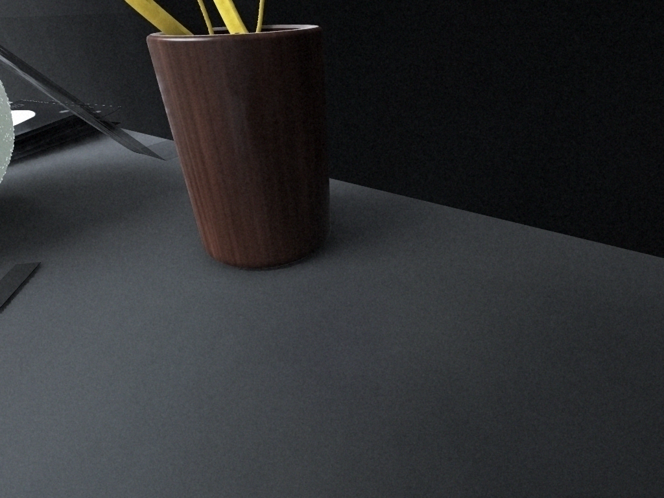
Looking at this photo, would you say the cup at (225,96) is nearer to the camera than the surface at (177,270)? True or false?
True.
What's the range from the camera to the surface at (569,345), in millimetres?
145mm.
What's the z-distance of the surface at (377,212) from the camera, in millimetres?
243mm.
